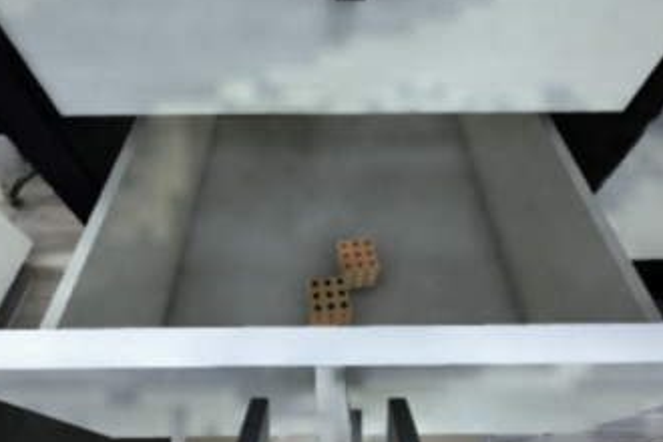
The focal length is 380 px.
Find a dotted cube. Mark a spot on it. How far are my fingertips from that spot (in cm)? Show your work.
Where the fingertips would meet: pixel (328, 417), depth ~ 15.1 cm
Dotted cube: pixel (358, 262), depth ~ 29.8 cm
Ahead = object depth - fingertip depth = 29.8 - 15.1 = 14.7 cm
Right of the fingertips ~ 2.3 cm
Down from the fingertips ~ -4.4 cm
Total distance = sqrt(ahead**2 + right**2 + down**2) = sqrt(14.7**2 + 2.3**2 + (-4.4)**2) = 15.5 cm
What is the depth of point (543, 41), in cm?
19.1
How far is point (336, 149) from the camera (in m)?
0.425
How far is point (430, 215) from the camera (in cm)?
36.8
